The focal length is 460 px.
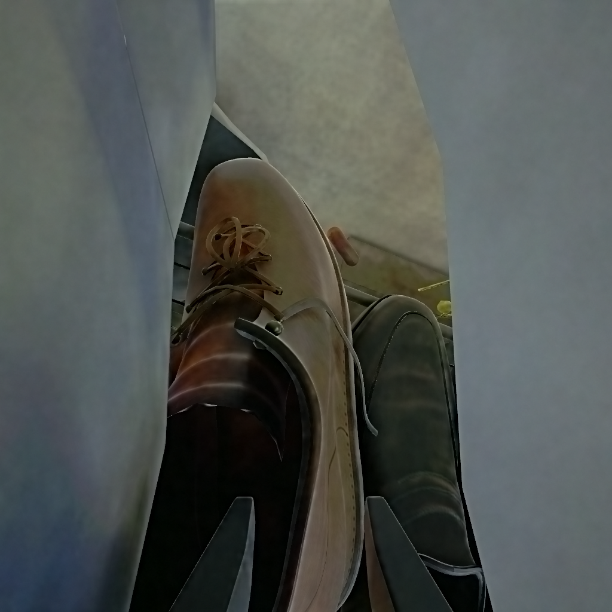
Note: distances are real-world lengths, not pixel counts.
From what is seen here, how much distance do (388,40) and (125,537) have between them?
48.4cm

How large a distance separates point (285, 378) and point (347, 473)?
88 mm

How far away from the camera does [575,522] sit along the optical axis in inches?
1.66

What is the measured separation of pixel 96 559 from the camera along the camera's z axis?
0.081 meters

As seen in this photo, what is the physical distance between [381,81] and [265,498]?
433 mm

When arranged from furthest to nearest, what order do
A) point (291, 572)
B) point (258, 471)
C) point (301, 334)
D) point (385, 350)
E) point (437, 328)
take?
point (437, 328)
point (385, 350)
point (258, 471)
point (301, 334)
point (291, 572)

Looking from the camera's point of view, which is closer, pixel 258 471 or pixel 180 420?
pixel 180 420

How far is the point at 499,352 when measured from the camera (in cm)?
5.4

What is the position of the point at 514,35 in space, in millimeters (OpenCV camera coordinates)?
(25, -33, 56)

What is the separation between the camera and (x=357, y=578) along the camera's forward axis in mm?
255

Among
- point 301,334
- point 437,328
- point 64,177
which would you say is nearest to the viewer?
point 64,177

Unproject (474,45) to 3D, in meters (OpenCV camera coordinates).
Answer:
(0.023, -0.035, 0.063)

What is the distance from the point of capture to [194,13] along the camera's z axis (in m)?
0.124

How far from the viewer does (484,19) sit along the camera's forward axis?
0.197 feet

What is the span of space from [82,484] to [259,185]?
9.98 inches

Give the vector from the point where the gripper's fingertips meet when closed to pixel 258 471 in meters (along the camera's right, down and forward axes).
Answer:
(-0.028, 0.045, 0.152)

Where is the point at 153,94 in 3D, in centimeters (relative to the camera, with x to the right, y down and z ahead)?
(-3.5, -4.9, 10.7)

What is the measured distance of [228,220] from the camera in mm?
275

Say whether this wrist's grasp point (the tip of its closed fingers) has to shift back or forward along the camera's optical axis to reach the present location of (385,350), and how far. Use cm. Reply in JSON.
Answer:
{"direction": "forward", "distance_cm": 21.7}

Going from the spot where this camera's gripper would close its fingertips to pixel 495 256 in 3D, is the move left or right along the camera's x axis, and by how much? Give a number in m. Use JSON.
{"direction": "right", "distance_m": 0.023}

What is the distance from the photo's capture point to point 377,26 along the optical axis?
44.1 cm

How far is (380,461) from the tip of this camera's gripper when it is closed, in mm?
183

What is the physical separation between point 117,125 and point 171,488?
165 millimetres

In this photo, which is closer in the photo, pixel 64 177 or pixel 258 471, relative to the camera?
pixel 64 177

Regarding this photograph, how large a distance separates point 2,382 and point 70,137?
34 mm

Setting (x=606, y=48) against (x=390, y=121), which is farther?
(x=390, y=121)

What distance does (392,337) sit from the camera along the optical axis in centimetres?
33.6
